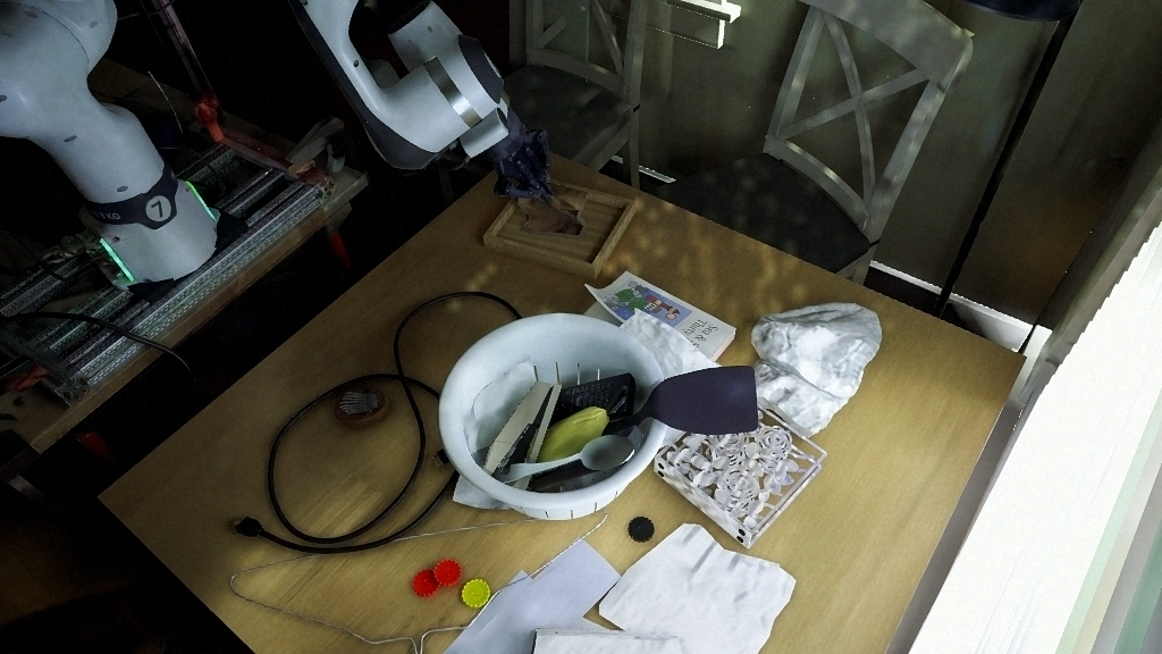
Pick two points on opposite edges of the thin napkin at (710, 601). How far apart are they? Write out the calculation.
True size ≈ 16.6 cm
Edge pixels: (634, 564), (770, 631)
Size in the image = √((770 − 634)² + (631 − 564)²) = 152 px
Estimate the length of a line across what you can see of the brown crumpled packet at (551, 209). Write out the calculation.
True size ≈ 8.7 cm
Edge pixels: (548, 235), (555, 184)
Size in the image = √((555 − 548)² + (235 − 184)²) = 51 px
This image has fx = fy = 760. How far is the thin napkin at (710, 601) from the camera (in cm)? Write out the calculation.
Distance = focal length × true size / size in the image = 760 × 16.6 / 152 = 83.0 cm
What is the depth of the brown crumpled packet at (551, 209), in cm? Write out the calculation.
Distance = focal length × true size / size in the image = 760 × 8.7 / 51 = 129.6 cm
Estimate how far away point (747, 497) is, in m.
0.95
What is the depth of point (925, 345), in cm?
108.9
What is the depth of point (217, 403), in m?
1.09
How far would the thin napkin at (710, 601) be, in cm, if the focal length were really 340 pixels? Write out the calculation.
Distance = focal length × true size / size in the image = 340 × 16.6 / 152 = 37.1 cm
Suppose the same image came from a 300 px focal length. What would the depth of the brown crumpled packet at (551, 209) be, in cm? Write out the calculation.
Distance = focal length × true size / size in the image = 300 × 8.7 / 51 = 51.2 cm
